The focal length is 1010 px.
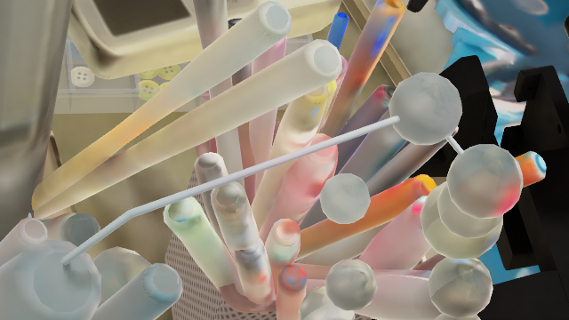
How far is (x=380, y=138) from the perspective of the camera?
363mm

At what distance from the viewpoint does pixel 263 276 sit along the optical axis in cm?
32.6

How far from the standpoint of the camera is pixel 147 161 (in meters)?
0.291

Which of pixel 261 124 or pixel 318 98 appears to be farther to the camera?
pixel 261 124

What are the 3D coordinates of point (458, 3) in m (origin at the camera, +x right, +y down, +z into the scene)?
(0.096, -0.087, 0.556)

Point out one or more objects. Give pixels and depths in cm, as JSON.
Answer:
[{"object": "translucent pen", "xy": [234, 203], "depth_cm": 27.8}]

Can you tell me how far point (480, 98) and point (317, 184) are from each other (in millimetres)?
104

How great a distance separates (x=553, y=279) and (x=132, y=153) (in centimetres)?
16.0

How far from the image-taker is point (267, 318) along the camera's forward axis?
36.2 centimetres

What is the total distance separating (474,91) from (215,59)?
19.9cm

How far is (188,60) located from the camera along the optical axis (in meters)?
0.493

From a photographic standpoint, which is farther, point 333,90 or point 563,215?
point 563,215

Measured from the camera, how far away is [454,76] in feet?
1.352

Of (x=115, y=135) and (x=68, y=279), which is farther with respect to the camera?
(x=115, y=135)

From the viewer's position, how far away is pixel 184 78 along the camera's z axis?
246 mm

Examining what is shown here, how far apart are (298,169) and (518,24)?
260 millimetres

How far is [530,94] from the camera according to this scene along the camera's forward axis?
421 mm

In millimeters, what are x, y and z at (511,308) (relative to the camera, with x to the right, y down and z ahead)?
(81, 53, 360)
